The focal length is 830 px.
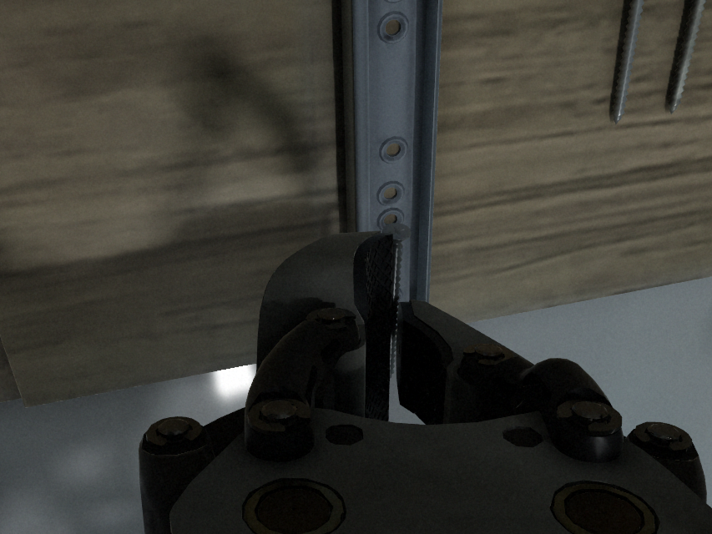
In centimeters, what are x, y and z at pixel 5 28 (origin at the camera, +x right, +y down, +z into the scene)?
(-7.2, -4.9, 16.9)

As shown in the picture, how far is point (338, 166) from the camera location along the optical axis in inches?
8.27

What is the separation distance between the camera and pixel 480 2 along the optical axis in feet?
0.639

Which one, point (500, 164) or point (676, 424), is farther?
point (676, 424)

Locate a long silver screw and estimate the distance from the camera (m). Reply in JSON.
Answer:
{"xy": [689, 44], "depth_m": 0.213}

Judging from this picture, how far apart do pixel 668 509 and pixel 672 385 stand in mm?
274

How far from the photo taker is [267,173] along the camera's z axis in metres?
0.206

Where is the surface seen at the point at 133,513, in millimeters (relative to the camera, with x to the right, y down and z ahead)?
(-83, 92, 307)

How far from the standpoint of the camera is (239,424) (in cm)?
14.7

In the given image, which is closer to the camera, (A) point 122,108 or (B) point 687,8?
(A) point 122,108

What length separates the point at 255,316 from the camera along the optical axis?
0.756 ft

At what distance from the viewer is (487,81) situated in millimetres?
208

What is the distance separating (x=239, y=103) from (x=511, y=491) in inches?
4.63

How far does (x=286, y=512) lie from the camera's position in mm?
104

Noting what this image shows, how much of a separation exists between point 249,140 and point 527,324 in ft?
0.505

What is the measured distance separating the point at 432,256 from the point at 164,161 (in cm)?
8.1

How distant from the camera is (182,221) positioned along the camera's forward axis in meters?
0.207
